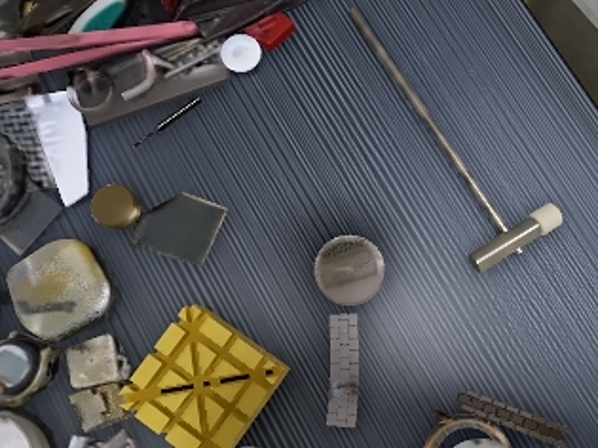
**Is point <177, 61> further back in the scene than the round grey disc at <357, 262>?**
Yes.

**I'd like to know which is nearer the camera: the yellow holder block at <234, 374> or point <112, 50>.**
The yellow holder block at <234, 374>.

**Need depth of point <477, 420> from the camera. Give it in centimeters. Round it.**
18 centimeters.

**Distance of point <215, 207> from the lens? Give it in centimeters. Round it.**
23 centimeters.

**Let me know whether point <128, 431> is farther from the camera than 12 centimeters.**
Yes.

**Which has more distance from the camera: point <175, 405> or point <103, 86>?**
Point <103, 86>.

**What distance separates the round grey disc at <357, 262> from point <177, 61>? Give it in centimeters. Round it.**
13 centimeters.

